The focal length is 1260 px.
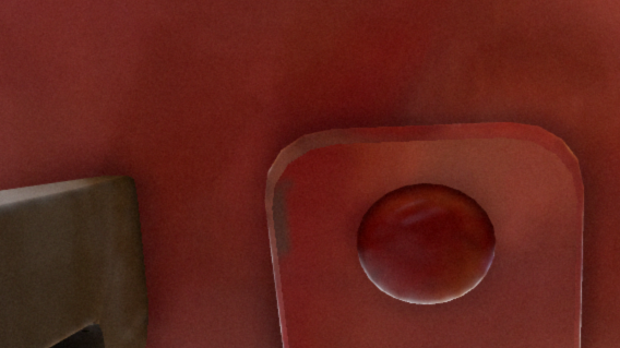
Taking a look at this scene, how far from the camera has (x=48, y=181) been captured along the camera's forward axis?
104 millimetres

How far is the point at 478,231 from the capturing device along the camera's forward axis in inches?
3.85

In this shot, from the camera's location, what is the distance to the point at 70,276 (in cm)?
8.5

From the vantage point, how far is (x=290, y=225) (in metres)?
0.101

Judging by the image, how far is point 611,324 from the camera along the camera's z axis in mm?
108

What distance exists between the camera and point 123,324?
0.100 meters

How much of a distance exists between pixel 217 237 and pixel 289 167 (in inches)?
0.45

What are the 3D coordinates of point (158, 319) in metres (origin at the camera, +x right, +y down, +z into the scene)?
(-0.013, 0.013, 0.110)

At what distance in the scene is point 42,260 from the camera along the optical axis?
79 mm

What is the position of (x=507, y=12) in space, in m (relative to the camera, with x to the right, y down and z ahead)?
(0.015, -0.012, 0.096)

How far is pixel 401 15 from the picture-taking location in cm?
9.6

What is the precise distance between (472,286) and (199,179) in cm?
2.4

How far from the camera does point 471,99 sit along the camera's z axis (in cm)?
9.9

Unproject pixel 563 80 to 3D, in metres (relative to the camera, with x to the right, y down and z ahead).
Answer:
(0.020, -0.007, 0.098)

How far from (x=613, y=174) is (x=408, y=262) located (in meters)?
0.019
